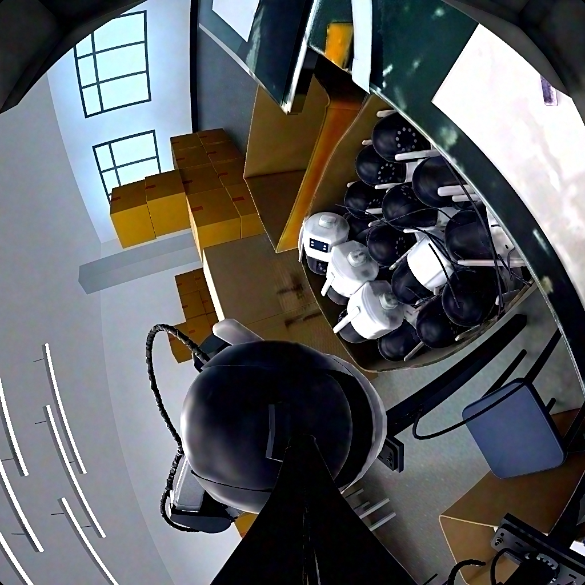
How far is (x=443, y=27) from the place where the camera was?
6.58 inches

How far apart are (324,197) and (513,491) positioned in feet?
3.377

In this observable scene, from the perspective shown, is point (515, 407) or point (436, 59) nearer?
point (436, 59)

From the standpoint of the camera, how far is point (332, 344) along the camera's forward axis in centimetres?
188.2

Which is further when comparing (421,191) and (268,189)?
(268,189)

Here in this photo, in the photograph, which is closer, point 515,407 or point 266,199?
point 515,407

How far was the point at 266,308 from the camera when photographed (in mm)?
1820

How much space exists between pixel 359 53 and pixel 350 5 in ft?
0.366

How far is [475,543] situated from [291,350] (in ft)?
3.716

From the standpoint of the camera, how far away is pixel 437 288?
52.3 cm

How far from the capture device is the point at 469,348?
1121mm

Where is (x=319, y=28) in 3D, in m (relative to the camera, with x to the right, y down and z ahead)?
(0.045, -0.433, 0.321)

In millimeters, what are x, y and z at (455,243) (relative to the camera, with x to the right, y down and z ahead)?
(277, -84, 424)

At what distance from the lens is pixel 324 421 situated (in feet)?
0.393

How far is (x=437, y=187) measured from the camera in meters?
0.435

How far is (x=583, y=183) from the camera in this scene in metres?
0.124

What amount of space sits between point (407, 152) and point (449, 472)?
1.842 m
